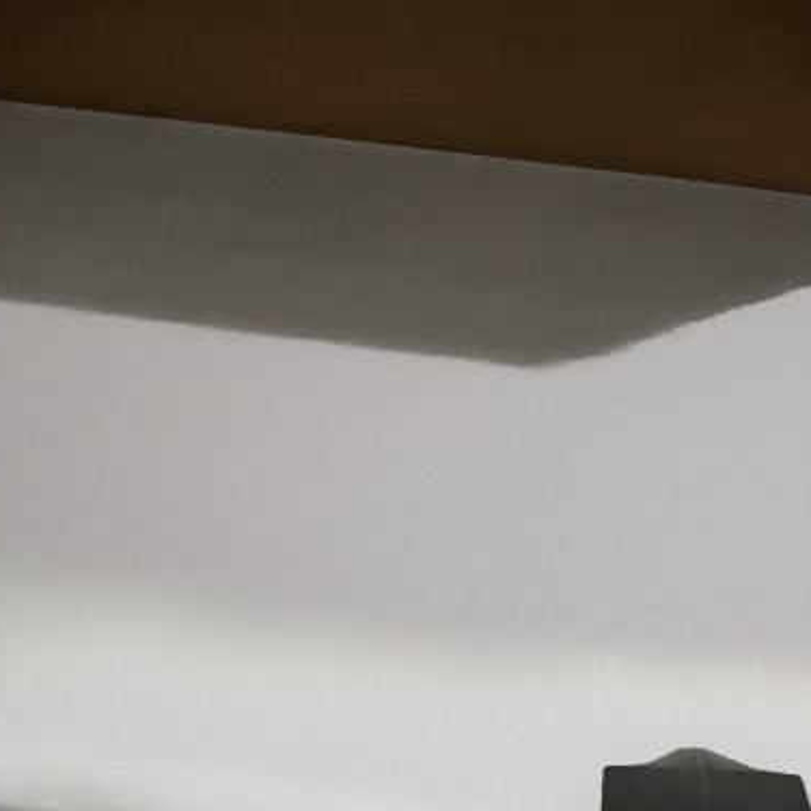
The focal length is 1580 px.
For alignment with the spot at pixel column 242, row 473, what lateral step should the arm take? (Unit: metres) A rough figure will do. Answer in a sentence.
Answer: The lateral offset of the spot at pixel column 242, row 473 from the gripper fingertips is 0.08 metres to the left.
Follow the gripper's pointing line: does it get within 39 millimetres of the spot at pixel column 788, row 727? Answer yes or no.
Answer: Yes.
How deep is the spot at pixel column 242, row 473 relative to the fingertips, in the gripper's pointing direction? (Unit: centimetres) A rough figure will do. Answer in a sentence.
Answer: Measured along the approach axis, the fingertips are short of the spot at pixel column 242, row 473 by 6 centimetres.
